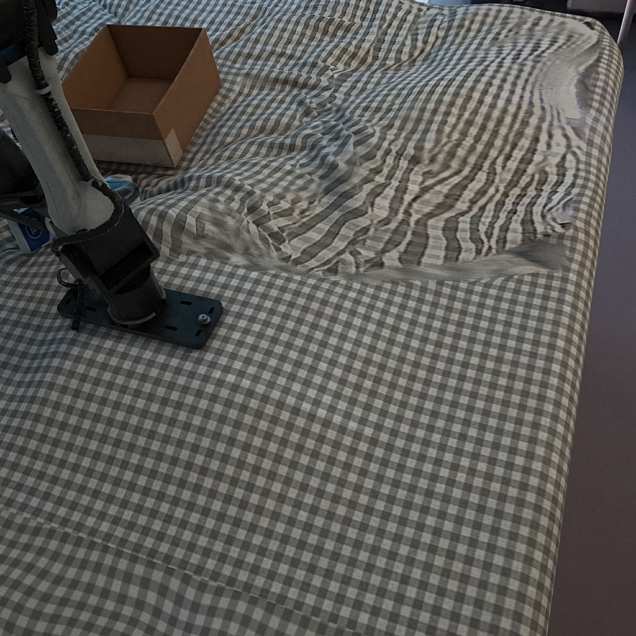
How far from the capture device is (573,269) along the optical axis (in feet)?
3.116

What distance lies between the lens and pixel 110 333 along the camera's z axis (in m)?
0.892

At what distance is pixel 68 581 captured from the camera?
0.753 m

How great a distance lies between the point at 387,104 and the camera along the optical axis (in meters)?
1.155

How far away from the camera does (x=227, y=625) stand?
0.711m

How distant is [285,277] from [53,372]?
0.300 metres

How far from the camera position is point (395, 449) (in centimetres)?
80.7

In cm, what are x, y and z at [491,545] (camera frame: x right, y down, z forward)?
(17.2, 22.5, 73.5)

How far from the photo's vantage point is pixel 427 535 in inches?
29.41

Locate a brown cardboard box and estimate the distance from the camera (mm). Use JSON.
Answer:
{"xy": [122, 70], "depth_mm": 1333}

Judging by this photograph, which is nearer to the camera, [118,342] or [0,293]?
[118,342]

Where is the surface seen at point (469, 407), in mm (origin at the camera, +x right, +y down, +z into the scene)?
(171, 101, 833)

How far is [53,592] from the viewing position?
0.748m

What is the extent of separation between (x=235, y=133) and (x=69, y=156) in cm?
51.7

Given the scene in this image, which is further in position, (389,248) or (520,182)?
(520,182)

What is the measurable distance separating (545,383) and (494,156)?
392mm

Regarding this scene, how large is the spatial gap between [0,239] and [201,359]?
41.3 centimetres

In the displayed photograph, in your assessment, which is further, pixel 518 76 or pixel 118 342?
pixel 518 76
